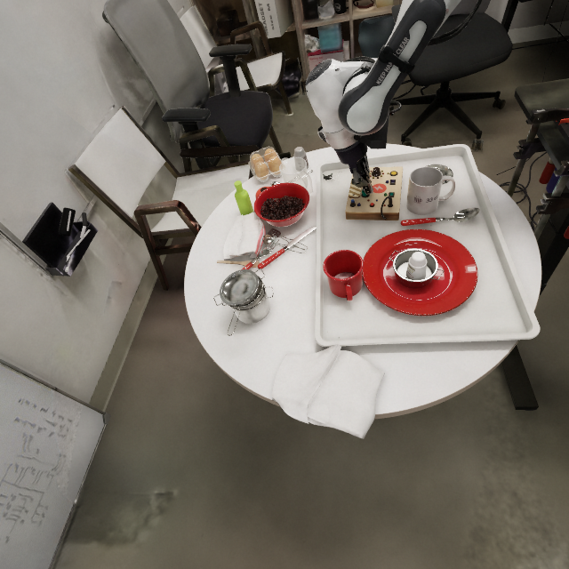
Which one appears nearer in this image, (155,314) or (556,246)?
(556,246)

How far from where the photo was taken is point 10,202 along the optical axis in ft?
4.10

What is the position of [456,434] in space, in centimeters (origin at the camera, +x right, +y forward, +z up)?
(61.9, 134.3, -53.9)

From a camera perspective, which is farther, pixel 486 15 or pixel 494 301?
pixel 486 15

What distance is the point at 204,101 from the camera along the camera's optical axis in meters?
2.19

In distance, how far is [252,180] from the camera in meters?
1.25

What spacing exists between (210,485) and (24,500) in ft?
2.02

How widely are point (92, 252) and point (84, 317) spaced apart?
285 mm

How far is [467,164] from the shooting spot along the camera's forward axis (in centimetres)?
107.6

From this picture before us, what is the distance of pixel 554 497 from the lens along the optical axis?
3.883 feet

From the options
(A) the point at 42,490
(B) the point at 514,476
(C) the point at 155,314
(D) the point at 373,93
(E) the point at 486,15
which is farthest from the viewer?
(E) the point at 486,15

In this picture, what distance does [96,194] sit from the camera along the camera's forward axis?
1.55 meters

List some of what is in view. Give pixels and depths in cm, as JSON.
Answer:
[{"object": "red cup", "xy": [344, 265], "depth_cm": 91.9}, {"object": "spoon", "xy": [458, 217], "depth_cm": 97.6}, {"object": "desk chair", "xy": [482, 51], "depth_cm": 195.3}, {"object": "white folded towel", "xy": [308, 393], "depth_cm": 76.2}, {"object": "guest chair", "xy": [118, 166], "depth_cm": 166.7}, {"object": "office chair", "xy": [176, 68], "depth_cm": 190.3}]

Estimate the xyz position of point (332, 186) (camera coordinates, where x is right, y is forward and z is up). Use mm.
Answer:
(146, 1146, 302)

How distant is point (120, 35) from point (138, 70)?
1.293 ft

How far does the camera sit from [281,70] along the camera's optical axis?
96.01 inches

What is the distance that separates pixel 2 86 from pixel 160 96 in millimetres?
675

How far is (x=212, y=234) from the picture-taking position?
113.0 cm
